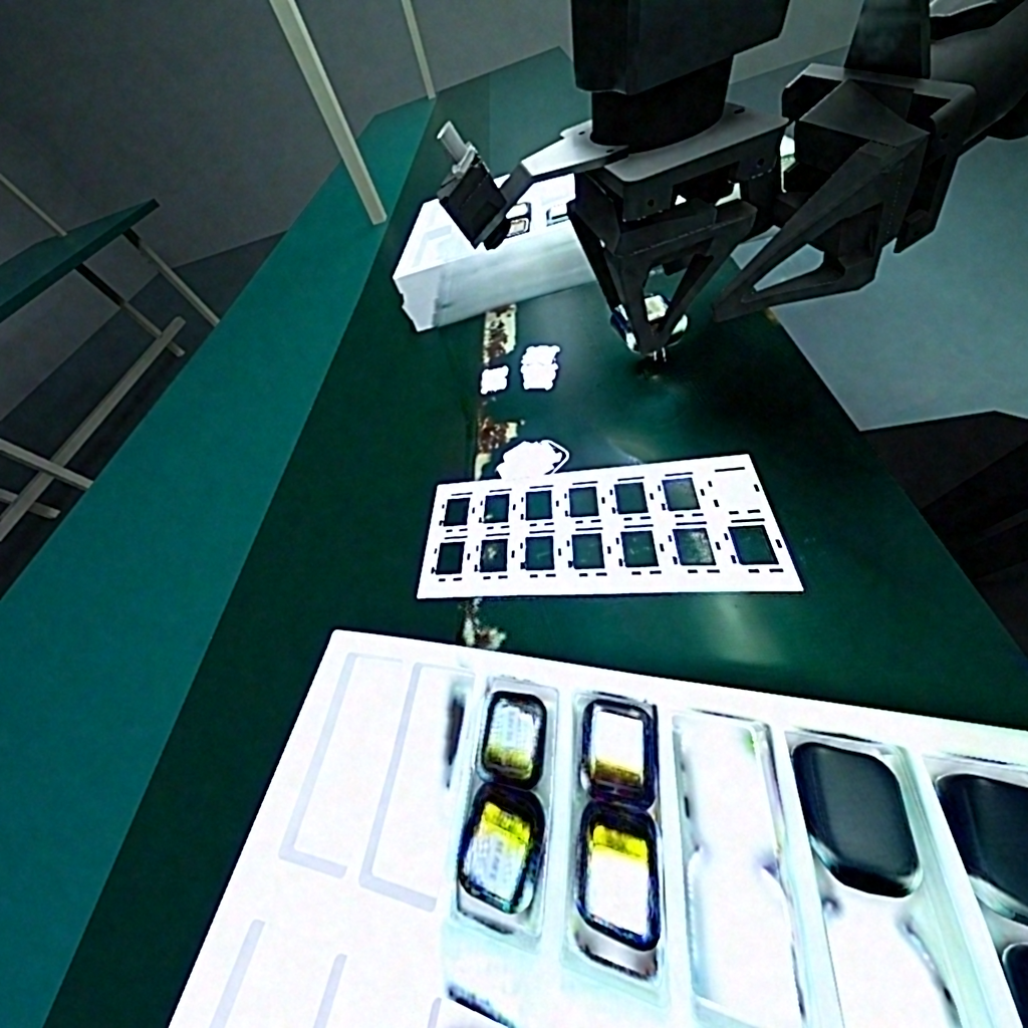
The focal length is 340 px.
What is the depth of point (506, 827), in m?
0.182
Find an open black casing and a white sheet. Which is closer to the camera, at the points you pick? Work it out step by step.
Open black casing: pixel (631, 775), depth ~ 18.2 cm
White sheet: pixel (737, 488), depth ~ 27.1 cm
Compare the depths: 18.2 < 27.1
Closer: open black casing
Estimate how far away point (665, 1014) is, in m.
0.142
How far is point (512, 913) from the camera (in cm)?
16.6
